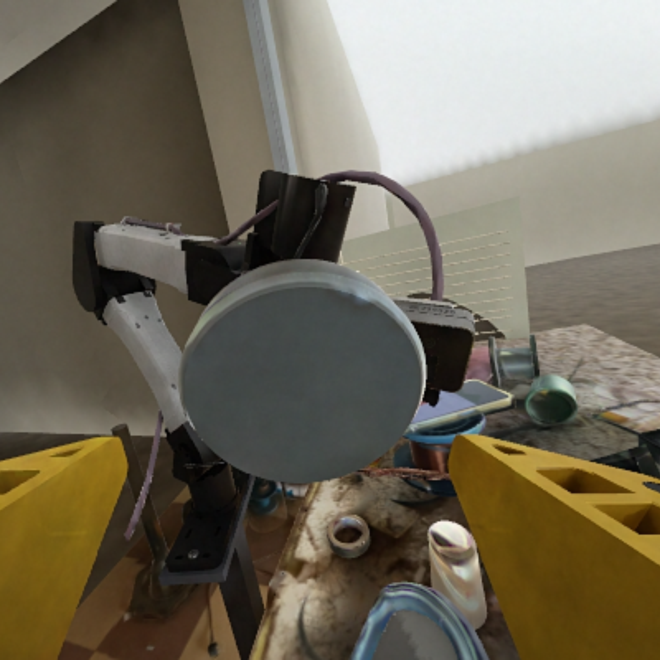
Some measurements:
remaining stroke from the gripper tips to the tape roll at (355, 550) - 0.15 m
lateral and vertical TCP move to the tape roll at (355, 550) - Right 0.08 m, down 0.30 m
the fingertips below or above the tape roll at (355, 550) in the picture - Above
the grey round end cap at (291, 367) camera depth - 0.10 m
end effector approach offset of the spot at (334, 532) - 0.18 m
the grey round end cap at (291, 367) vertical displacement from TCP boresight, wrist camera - Up 0.02 m
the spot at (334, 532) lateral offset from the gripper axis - Right 0.06 m
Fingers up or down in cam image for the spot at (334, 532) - Down
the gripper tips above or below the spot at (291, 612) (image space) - Above
